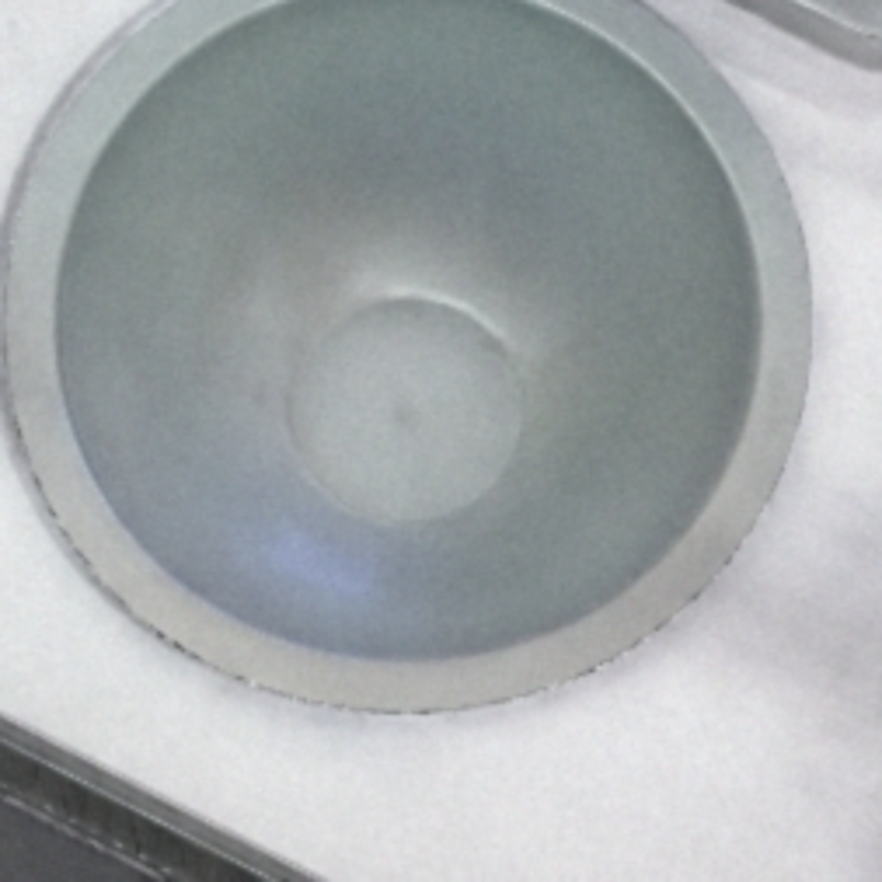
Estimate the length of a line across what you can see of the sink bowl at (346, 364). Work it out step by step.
True size ≈ 16.4 cm
Edges: (4, 324), (812, 324)
Size in pixels = 812 − 4 = 808 px
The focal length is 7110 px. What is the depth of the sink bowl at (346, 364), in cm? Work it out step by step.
Depth = focal length × true size / size in pixels = 7110 × 16.4 / 808 = 144.3 cm
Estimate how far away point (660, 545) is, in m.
1.450
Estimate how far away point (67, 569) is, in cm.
143.4
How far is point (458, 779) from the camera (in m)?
1.416
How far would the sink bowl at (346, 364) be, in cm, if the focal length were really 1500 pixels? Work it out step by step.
Depth = focal length × true size / size in pixels = 1500 × 16.4 / 808 = 30.4 cm
